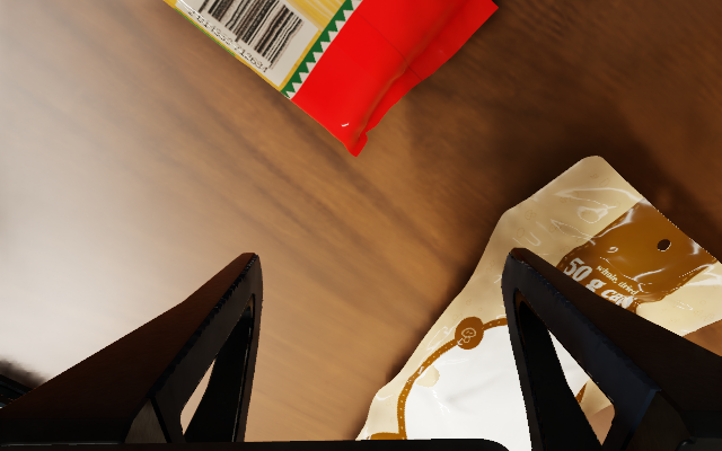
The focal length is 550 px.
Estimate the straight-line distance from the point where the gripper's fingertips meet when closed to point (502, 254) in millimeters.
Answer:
136

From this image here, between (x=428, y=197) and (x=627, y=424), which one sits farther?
(x=428, y=197)

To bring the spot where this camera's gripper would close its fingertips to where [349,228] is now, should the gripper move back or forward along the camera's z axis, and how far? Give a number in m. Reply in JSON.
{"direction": "forward", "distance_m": 0.127}

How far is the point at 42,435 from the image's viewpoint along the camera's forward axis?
2.86 inches

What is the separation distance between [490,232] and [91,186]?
0.20 m

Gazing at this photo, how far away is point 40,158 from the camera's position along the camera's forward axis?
24.2 cm

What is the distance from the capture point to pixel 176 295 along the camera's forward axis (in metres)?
0.27

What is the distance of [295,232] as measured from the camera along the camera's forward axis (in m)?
0.27

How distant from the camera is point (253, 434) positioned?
0.31m

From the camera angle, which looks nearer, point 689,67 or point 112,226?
point 112,226

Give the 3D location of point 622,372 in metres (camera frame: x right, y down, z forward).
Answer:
(0.042, 0.024, 0.088)

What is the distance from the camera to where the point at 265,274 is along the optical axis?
0.28 metres

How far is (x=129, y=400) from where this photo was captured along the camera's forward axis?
3.09 inches

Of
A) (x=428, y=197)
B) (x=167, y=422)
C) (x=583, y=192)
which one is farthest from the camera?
(x=428, y=197)

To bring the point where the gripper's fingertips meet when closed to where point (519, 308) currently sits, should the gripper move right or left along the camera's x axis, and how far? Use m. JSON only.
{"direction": "right", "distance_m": 0.034}

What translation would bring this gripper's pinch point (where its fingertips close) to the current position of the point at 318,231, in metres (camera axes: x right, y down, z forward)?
(-0.027, -0.008, 0.125)

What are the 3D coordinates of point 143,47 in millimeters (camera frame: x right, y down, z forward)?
(-93, -76, 235)

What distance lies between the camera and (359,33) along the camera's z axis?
0.22 meters

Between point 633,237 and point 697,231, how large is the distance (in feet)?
0.25

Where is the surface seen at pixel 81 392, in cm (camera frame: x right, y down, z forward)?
(-4.1, 2.5, 8.1)

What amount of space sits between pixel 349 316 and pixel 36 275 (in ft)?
0.50

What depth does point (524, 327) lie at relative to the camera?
5.41 inches

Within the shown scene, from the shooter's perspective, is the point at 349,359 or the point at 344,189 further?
the point at 349,359

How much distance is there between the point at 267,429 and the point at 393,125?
0.18 metres

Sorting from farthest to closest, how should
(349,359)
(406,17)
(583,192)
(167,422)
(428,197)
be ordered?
(349,359)
(428,197)
(583,192)
(406,17)
(167,422)

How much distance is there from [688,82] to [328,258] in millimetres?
206

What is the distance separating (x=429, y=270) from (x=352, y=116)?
98 millimetres
